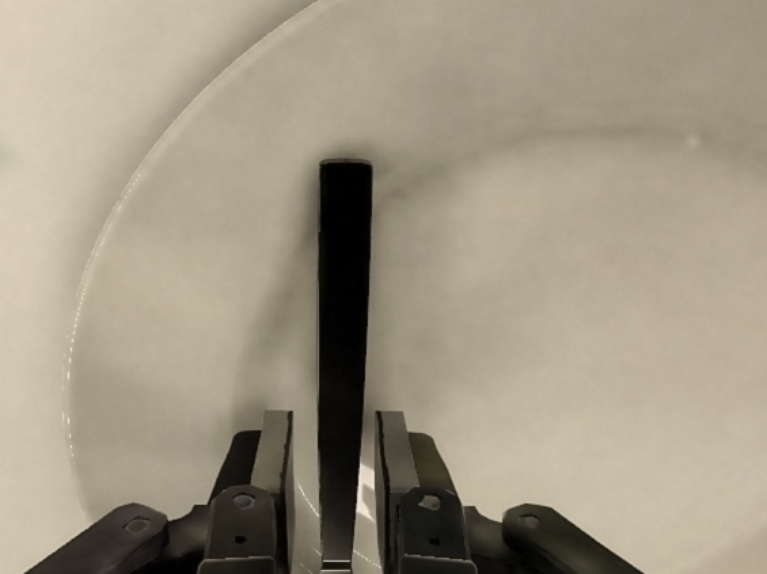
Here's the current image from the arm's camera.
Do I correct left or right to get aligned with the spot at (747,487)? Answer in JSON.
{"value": "right"}

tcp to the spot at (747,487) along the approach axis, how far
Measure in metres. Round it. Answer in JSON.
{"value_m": 0.02}

